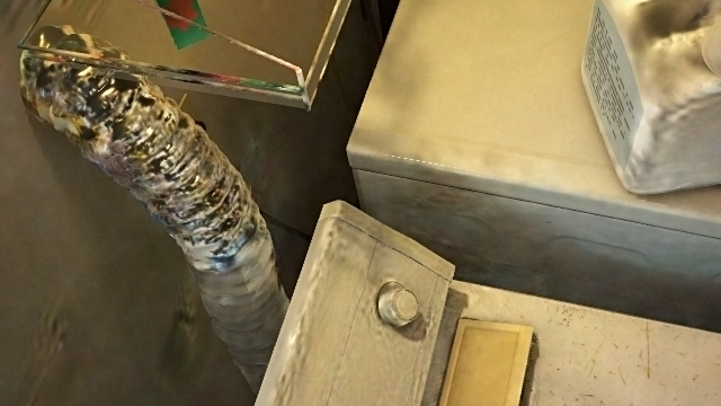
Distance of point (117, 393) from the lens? approximately 1072 mm
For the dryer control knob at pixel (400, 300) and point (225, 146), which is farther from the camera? point (225, 146)
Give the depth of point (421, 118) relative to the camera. approximately 999 mm
